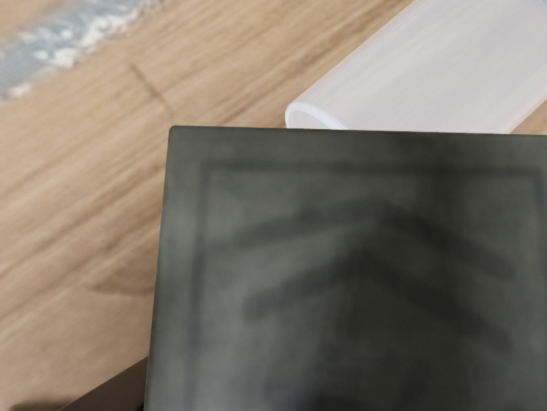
<question>How far from the camera would you say the spot at pixel column 523, row 336 is, in cm?</question>
<answer>Approximately 7.5 centimetres</answer>
<question>Guess how far the spot at pixel column 102, row 371 is from the lens. [cm]</question>
<answer>Approximately 18.8 centimetres</answer>
<question>How far away from the viewer does the spot at pixel column 459, row 298 sit, in cm?</question>
<answer>Approximately 7.6 centimetres</answer>
<question>Tell me the distance between the camera and the spot at pixel column 282, row 227. [cm]</question>
<answer>Approximately 7.9 centimetres</answer>
<question>How far away from the viewer does the spot at pixel column 291, row 212 sit, in cm?</question>
<answer>Approximately 8.0 centimetres</answer>
<question>Report the depth value at the spot at pixel column 367, row 361. [cm]</question>
<answer>Approximately 7.4 centimetres</answer>
<question>Range to the spot at pixel column 332, row 207, in cm?</question>
<answer>Approximately 8.0 centimetres</answer>
